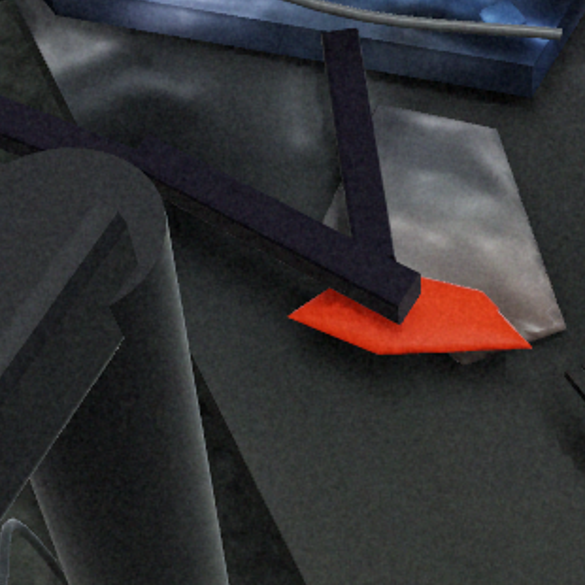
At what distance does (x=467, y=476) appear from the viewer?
566mm

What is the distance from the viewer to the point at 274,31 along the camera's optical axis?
2.119 feet

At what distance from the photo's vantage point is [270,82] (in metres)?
0.65

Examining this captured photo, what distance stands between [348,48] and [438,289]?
0.10 meters

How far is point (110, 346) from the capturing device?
0.23 metres

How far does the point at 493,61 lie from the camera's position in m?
0.62

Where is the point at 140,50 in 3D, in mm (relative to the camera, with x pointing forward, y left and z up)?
(665, 56, 89)

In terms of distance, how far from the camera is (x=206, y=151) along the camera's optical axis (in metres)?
0.64

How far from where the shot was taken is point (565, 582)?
1.791 ft

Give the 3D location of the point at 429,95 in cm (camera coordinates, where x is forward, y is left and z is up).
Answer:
(64.7, -4.9, 7.1)

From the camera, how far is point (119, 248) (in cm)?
22.6

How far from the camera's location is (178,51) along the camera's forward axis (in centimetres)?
66.3

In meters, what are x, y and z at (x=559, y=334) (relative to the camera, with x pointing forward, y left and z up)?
(0.591, -0.088, -0.014)
